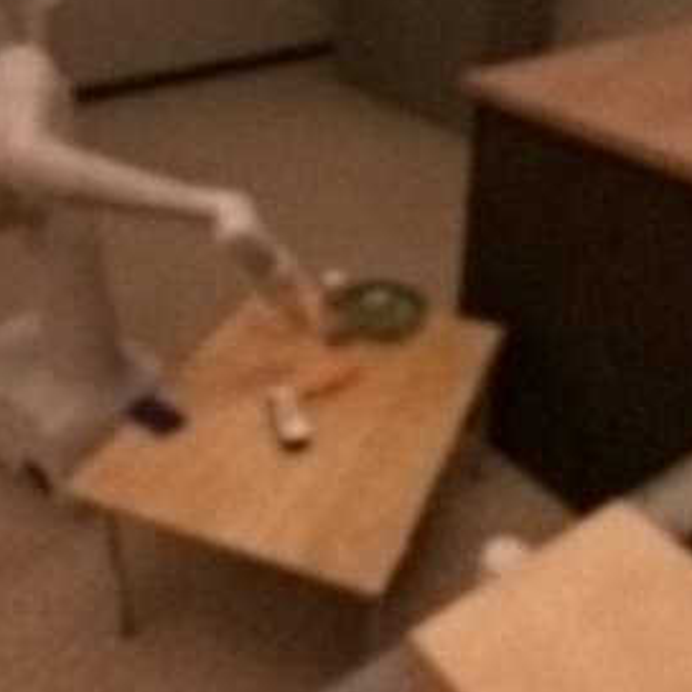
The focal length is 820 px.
Q1. Guess how far the green bowl located at column 400, row 304 is from the lens. Measure in metres. Digits only.
A1. 1.93

Q2. does the camera sit more than 0.9 m from pixel column 469, row 543
A2. yes

Q3. Does pixel column 204, row 382 sit beyond the 3 m mark from the camera?
A3. no

Q4. Which has the larger depth value, pixel column 563, row 670 or pixel column 311, row 471?
A4. pixel column 311, row 471

Q5. What's the straight distance from the green bowl located at column 400, row 304 over to pixel column 204, row 382 (metres)? Digits only.
A5. 0.51

